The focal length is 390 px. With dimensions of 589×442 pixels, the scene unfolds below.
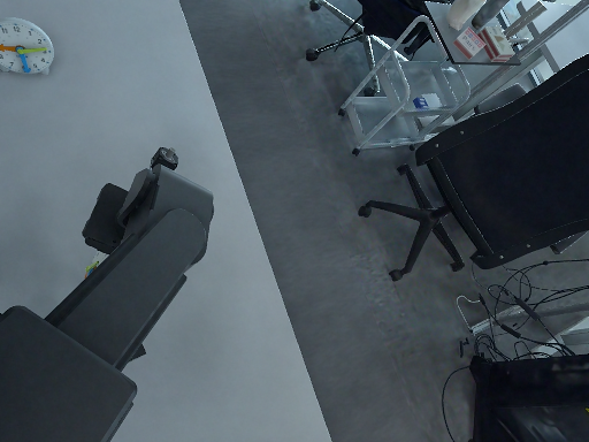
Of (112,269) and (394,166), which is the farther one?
(394,166)

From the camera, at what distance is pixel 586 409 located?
128.3 cm

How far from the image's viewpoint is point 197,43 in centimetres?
180.4

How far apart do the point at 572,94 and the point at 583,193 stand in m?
0.284

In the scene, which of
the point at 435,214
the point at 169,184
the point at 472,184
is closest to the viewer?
the point at 169,184

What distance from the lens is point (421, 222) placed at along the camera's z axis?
5.934 ft

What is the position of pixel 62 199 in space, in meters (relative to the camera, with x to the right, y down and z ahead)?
(-0.371, -0.034, 0.632)

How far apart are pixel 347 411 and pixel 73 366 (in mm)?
1460

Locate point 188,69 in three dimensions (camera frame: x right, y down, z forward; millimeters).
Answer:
(-221, -315, 821)

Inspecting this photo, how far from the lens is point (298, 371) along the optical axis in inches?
27.16

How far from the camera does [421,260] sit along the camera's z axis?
1.893 metres

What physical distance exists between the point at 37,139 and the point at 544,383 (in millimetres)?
1718

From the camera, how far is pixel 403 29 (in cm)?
171.4

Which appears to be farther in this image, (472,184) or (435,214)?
(435,214)

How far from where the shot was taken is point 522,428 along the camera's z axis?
5.052 ft

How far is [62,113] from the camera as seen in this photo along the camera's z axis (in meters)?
0.681

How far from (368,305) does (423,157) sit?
0.660 metres
